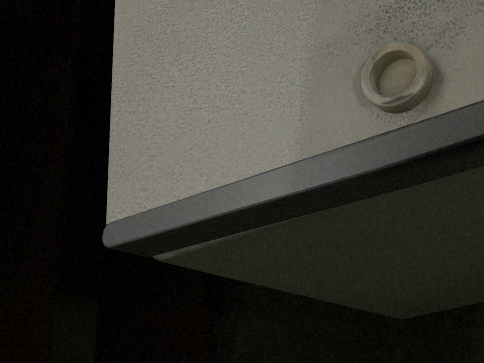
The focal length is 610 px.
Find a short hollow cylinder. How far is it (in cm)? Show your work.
Position in the image: (407, 65)
Edge pixels: (373, 102), (423, 52)
Span in the image = sqrt((423 - 373)^2 + (102 - 52)^2) = 71 px
True span: about 6.2 cm
Depth = focal length * true span / span in the image = 610 * 6.2 / 71 = 53.3 cm
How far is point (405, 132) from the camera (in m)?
0.529
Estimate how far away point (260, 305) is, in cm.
153.7
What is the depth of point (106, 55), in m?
1.448
